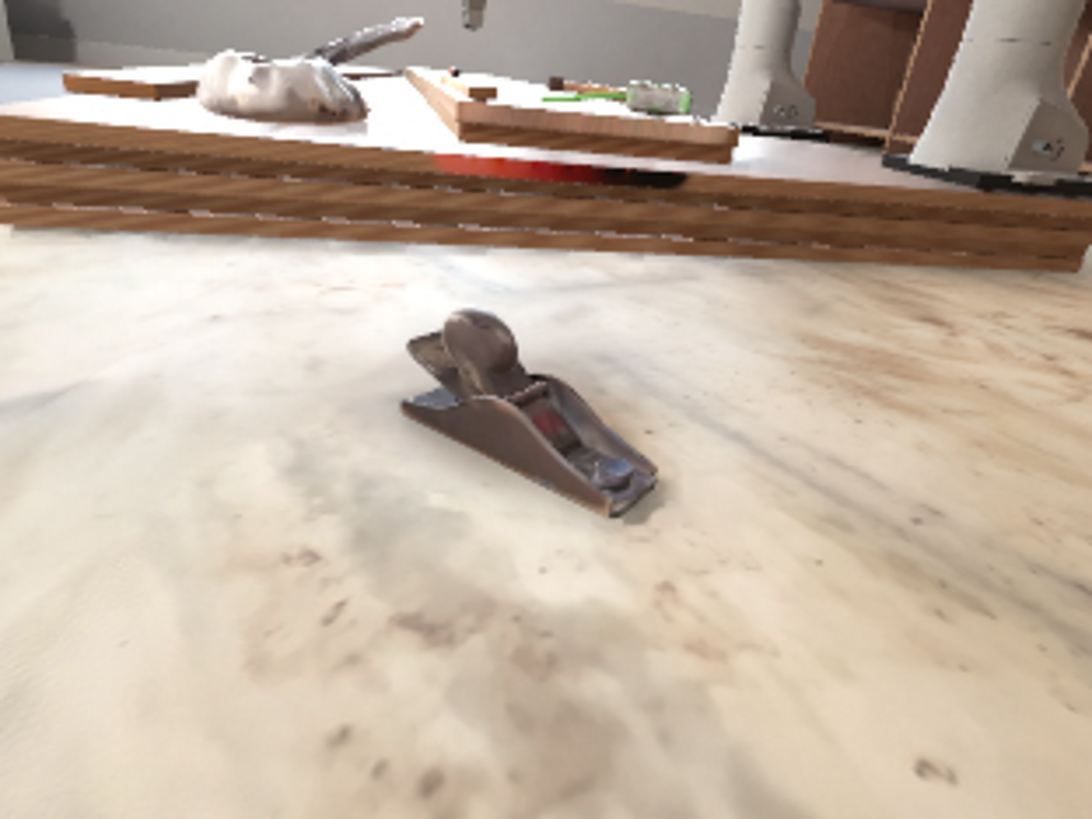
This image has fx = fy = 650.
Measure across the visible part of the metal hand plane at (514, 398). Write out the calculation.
Physical span ~ 13.6 cm
Edges: (407, 343), (657, 472)
Span in the image = sqrt((657 - 407)**2 + (472 - 343)**2) = 281 px
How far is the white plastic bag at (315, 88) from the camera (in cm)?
64.1
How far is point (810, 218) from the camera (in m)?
0.710
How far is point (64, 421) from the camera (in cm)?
30.1
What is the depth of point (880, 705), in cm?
20.0
